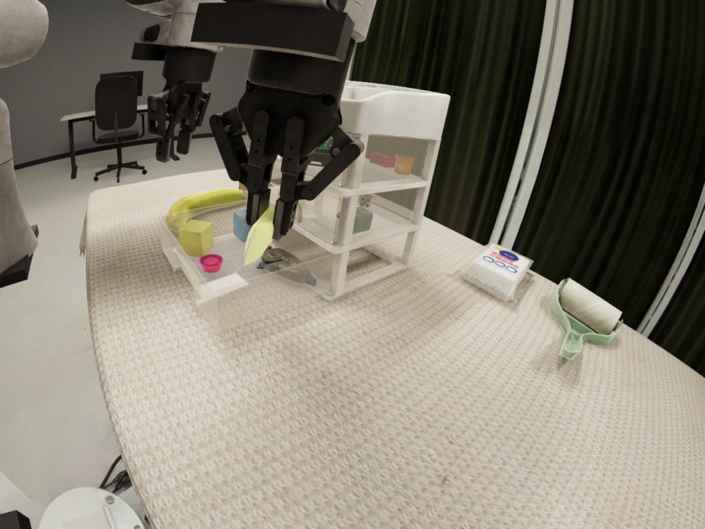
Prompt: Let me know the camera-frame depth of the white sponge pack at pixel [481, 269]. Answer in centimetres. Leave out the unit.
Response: 43.2

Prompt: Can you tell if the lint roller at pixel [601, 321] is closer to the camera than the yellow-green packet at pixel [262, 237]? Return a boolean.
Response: false

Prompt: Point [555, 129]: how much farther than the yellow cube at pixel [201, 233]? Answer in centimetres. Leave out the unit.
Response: 28.0

